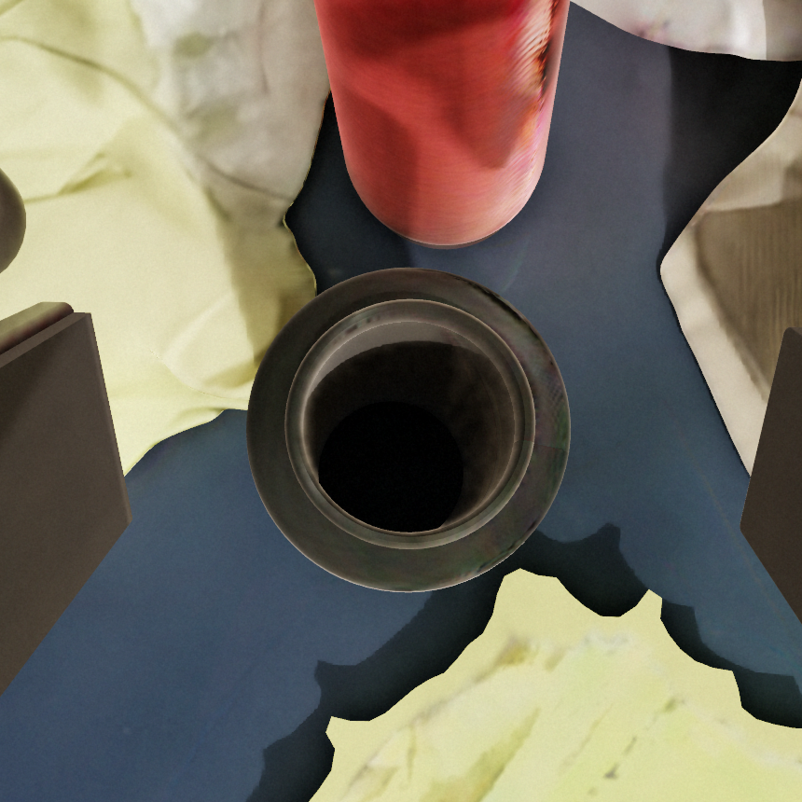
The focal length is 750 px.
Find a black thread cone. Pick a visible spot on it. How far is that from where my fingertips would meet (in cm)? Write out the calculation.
Where the fingertips would meet: pixel (441, 427), depth ≈ 9.5 cm
Black thread cone: pixel (470, 332), depth ≈ 10.3 cm
Forward = object depth - fingertip depth = 10.3 - 9.5 = 0.8 cm
Right of the fingertips ≈ 0.4 cm
Down from the fingertips ≈ -1.4 cm
Distance = √(forward² + right² + down²) = √(0.8² + 0.4² + (-1.4)²) = 1.7 cm
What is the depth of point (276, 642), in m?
0.22
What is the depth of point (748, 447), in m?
0.22
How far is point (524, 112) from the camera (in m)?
0.16
